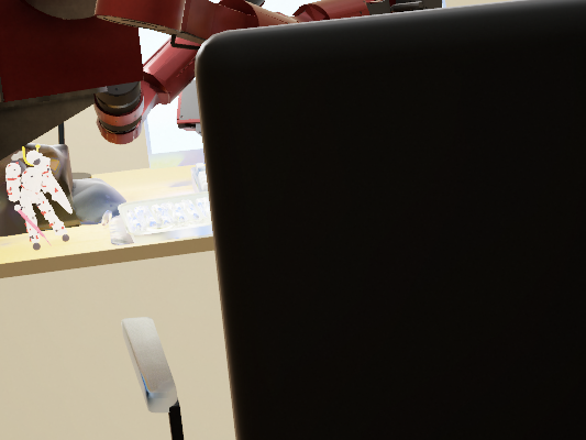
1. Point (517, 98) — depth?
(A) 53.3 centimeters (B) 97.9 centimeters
(B) 97.9 centimeters
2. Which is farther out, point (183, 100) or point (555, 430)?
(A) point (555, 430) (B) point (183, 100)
(B) point (183, 100)
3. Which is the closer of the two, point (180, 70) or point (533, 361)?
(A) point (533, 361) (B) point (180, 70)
(A) point (533, 361)
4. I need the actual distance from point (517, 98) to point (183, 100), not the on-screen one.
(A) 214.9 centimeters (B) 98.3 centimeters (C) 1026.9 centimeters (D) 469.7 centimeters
(B) 98.3 centimeters
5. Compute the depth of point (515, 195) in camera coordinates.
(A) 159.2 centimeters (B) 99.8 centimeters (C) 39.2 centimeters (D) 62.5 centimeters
(B) 99.8 centimeters
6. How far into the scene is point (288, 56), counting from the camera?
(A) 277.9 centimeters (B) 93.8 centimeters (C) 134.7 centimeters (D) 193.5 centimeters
(B) 93.8 centimeters
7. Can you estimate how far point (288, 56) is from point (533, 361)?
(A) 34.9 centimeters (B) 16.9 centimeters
(A) 34.9 centimeters
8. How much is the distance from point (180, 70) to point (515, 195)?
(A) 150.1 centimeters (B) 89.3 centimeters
(B) 89.3 centimeters
